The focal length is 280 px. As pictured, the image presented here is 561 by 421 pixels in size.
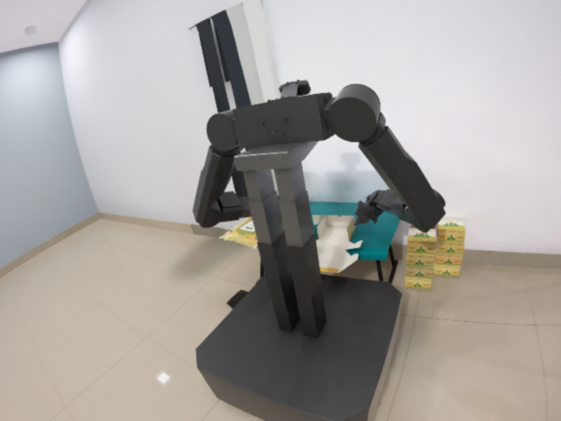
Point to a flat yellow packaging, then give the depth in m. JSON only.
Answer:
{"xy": [247, 231], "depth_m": 1.379}

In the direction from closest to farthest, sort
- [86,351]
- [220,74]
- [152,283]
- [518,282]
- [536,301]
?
[536,301] < [518,282] < [86,351] < [220,74] < [152,283]

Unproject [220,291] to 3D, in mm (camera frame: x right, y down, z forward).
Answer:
(-352, 476, 1569)

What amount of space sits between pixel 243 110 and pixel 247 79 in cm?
87.3

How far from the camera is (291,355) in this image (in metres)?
0.789

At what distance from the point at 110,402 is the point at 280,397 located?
83.9 centimetres

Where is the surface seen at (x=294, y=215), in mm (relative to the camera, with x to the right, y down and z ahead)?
(35, 12, 681)

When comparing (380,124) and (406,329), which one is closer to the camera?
(380,124)

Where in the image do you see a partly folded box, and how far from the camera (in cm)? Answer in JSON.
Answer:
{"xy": [332, 248], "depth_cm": 112.9}

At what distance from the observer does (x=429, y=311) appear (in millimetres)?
1100

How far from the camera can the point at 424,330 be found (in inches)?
39.85

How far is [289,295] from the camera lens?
0.857 m

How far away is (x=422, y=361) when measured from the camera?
873 mm

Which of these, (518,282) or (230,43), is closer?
(518,282)

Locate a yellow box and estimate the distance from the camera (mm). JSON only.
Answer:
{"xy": [418, 261], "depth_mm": 1202}

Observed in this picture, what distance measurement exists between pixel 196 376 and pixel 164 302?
2.149 feet

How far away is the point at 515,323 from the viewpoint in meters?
0.851

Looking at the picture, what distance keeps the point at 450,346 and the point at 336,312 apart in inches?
20.74

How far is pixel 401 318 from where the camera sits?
1.111 metres

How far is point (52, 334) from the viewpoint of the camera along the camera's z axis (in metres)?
1.281
